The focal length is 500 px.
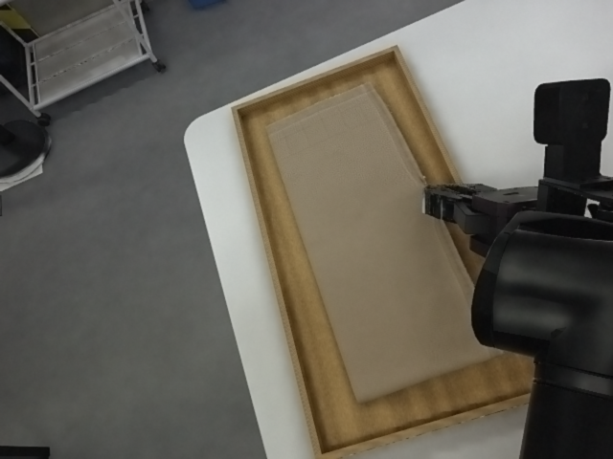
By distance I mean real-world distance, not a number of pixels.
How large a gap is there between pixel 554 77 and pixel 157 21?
6.283 ft

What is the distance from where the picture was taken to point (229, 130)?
2.490 feet

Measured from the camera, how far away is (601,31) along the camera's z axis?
675 millimetres

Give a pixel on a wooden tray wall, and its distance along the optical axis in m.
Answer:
[283, 307], 0.598 m

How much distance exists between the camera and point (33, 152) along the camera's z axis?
77.41 inches

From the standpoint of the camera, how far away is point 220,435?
1366 mm

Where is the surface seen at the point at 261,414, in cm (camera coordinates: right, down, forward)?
(-5.3, 21.6, 57.9)

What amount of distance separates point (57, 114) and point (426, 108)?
6.143 ft

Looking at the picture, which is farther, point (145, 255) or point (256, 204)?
point (145, 255)

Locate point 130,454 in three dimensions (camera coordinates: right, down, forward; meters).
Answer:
(-0.498, 0.639, 1.406)

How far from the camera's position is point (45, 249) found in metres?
1.789

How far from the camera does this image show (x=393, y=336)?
0.545 m

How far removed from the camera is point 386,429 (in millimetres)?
533

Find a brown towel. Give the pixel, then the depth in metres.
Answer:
[385,285], 0.567 metres

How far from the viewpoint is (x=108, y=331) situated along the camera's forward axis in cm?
158.7

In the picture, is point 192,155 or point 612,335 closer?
point 612,335

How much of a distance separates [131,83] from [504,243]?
6.618ft

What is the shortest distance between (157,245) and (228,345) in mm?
449

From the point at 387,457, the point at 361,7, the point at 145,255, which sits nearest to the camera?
the point at 387,457

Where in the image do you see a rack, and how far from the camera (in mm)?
[76,49], 2082 mm
